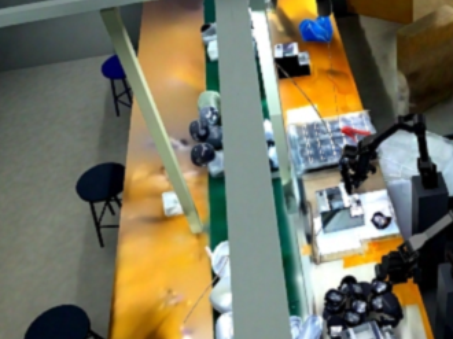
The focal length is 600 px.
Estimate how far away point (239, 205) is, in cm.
128.1
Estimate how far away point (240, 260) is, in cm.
118.0
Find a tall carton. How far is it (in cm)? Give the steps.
Pixel: (435, 47)
Edge pixels: (427, 13), (427, 109)
Apparent size = 109 - 13 = 96 px
Physical size ≈ 68.7 cm
Distance from the camera = focal length * physical size / apparent size = 600 * 68.7 / 96 = 429.4 cm
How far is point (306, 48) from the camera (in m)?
3.642
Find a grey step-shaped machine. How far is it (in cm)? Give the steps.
Pixel: (332, 201)
Edge pixels: (335, 186), (344, 228)
Apparent size = sqrt((344 - 335)^2 + (228 - 186)^2) = 43 px
Physical size ≈ 18.8 cm
Distance from the camera = focal length * physical size / apparent size = 600 * 18.8 / 43 = 262.3 cm
